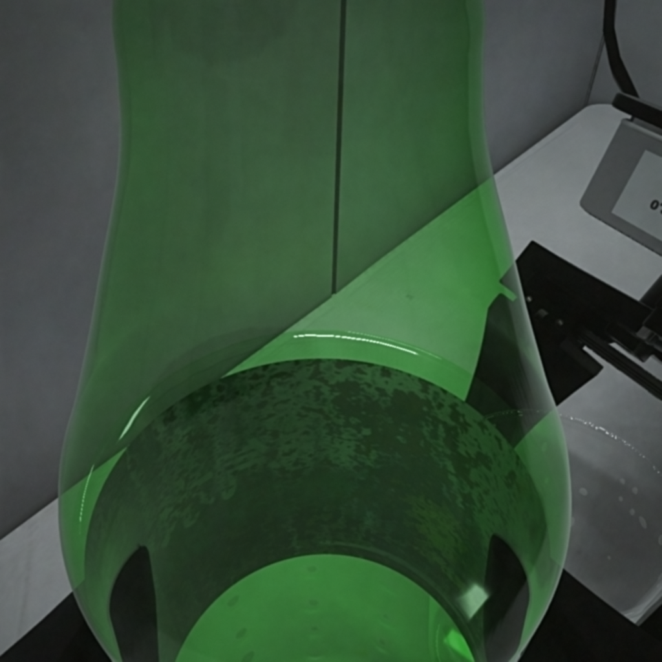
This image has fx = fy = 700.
1. delta depth the spot at pixel (0, 5) vs the spot at pixel (628, 630)? Roughly is fine.
12 cm.
2. Tell me which of the spot at pixel (591, 21) and the spot at pixel (41, 500) is more distant from the lens.
The spot at pixel (591, 21).
3. Give the 3D distance separating the spot at pixel (19, 570) and the spot at pixel (0, 5). Roughly is fine.
22 cm.
4. Give me the range from the camera to the spot at pixel (532, 125). Roughly is fine.
59 cm.
5. Who's farther from the camera here, the spot at pixel (558, 345) or the spot at pixel (19, 570)?
The spot at pixel (19, 570).
6. How far are the spot at pixel (591, 21) and the spot at pixel (41, 500) from each other? Roughly is fine.
58 cm.
